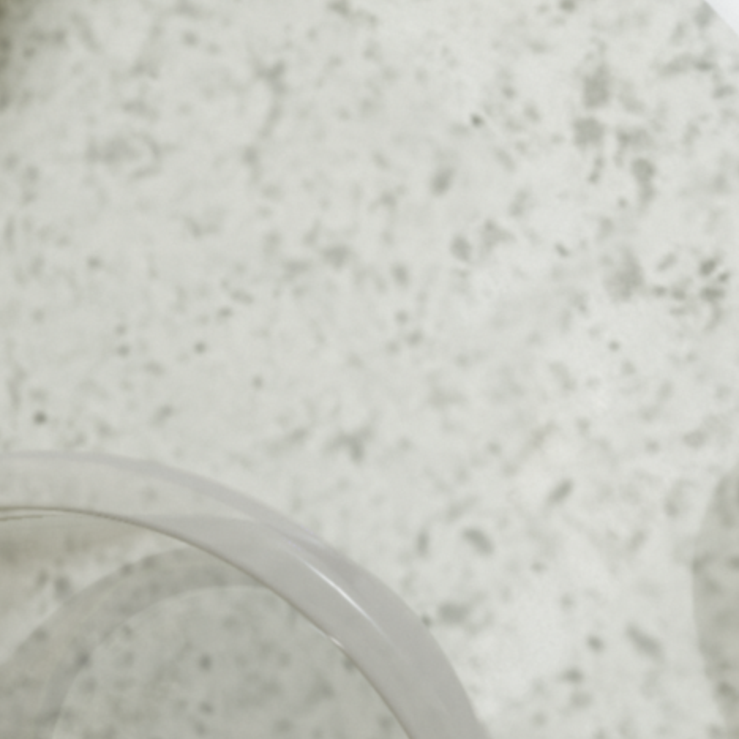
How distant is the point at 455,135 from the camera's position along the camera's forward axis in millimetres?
202

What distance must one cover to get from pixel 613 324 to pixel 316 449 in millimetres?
65

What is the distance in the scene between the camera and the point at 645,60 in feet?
0.635

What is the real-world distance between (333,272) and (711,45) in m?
0.088

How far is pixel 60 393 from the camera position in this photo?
0.218 metres

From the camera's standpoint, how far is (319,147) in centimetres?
20.8

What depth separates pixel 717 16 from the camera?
0.191 meters

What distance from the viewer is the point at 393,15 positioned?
8.10 inches

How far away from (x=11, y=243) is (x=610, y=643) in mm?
150

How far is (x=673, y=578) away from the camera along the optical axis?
0.187m

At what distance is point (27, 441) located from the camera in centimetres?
22.0

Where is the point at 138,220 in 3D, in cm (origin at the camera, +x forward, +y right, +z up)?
(21.6, -4.8, 3.1)

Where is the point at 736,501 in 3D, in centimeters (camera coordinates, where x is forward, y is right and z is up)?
(18.5, 7.1, -2.6)

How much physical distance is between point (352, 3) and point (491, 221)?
5.4cm

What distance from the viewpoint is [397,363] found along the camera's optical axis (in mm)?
202

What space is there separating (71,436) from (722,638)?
139 mm

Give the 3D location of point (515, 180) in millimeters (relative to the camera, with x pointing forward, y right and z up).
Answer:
(198, 30, 38)
